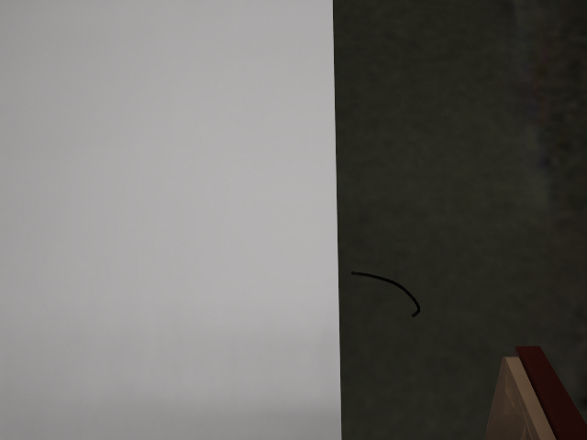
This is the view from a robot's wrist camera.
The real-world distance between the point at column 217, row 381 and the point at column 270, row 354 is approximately 3 cm.
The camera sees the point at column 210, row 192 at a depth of 32 cm.
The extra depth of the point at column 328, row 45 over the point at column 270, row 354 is 7 cm.
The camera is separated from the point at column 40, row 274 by 30 cm.
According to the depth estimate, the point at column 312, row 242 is 31 cm from the camera.
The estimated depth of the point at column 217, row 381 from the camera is 28 cm.
